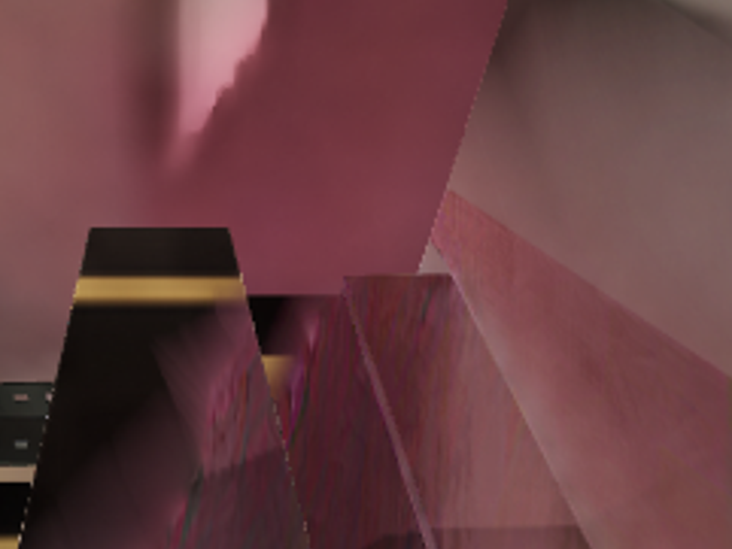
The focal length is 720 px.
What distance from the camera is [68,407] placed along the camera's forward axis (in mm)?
189

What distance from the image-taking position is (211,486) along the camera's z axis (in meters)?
0.172

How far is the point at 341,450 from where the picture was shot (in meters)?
0.314

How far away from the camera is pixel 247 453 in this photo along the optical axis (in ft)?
0.612

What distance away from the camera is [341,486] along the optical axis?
300mm

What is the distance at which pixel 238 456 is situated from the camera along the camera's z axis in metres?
0.185

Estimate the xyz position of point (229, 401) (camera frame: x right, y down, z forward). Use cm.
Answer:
(-4.2, 3.7, 20.6)

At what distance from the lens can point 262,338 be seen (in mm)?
354

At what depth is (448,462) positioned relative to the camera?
314mm

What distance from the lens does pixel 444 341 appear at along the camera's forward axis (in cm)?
37.0
